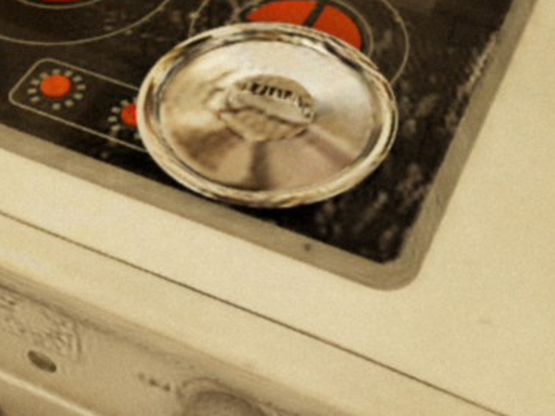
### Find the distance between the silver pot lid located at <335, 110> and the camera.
35.3 cm

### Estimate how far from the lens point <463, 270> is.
31.6 cm

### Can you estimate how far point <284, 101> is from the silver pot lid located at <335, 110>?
2.1 cm

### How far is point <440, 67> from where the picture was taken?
37.5 cm

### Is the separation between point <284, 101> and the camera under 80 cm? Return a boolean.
true

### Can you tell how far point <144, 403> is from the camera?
36.5 cm

